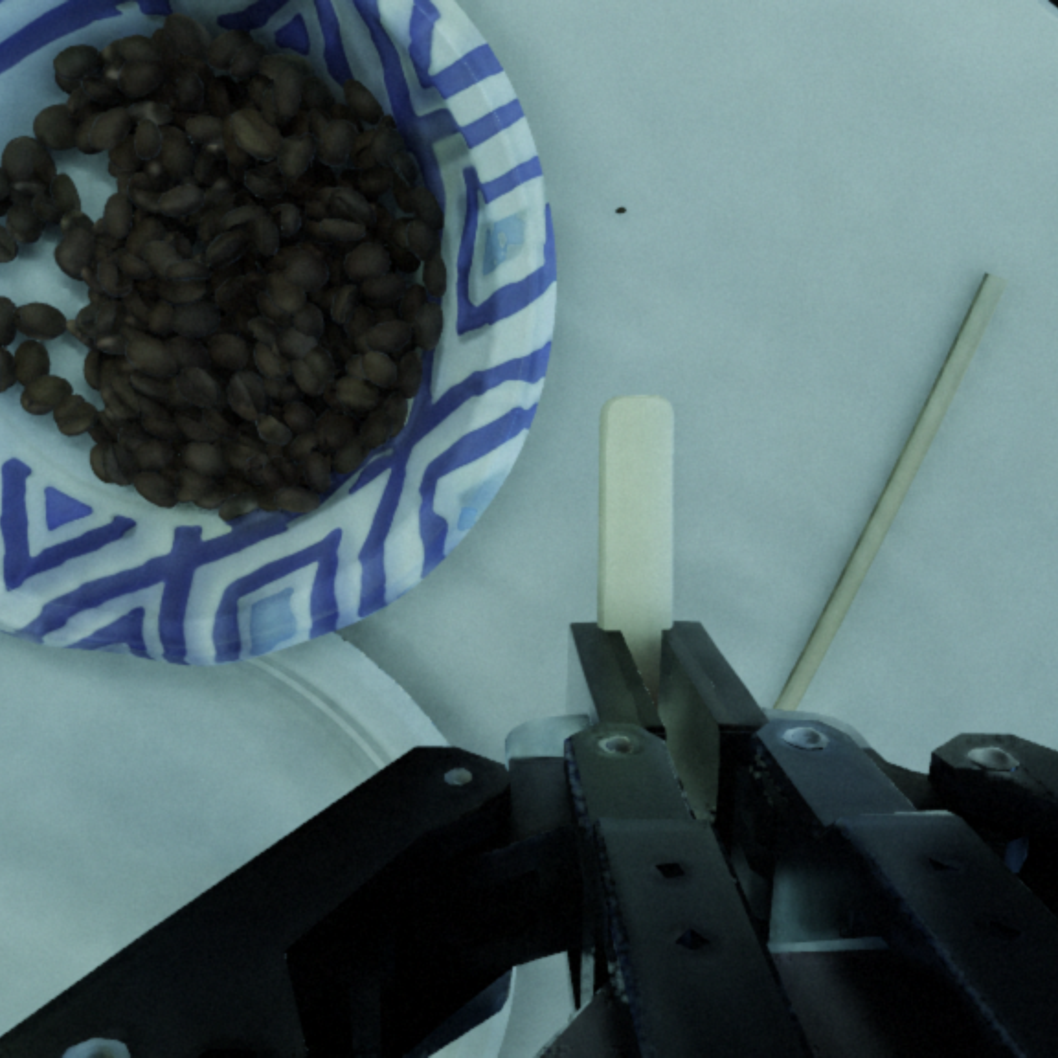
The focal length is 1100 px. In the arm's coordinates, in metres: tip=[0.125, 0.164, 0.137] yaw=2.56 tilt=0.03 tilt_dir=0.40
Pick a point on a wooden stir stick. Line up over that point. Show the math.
Wooden stir stick: at (968, 340)
Spot straight below the gripper: (556, 497)
Gap right in the image: about 0.092 m
Gap up in the image: about 0.037 m
Image right, in the arm's axes = (cos(yaw), sin(yaw)) = (cos(2.56), sin(2.56)) = (-0.836, 0.549)
Image up, in the arm's axes = (-sin(yaw), cos(yaw)) = (-0.549, -0.836)
Move = gap right * image right + gap up * image up = 0.092 * (-0.836, 0.549) + 0.037 * (-0.549, -0.836) = (-0.097, 0.020) m
Goal = tip + move = (0.125, 0.164) + (-0.097, 0.020) = (0.028, 0.184) m
Distance to move = sqrt((-0.097)^2 + 0.020^2) = 0.099 m
Lined up before the move (within 0.02 m)? 0.099 >= 0.02, so no
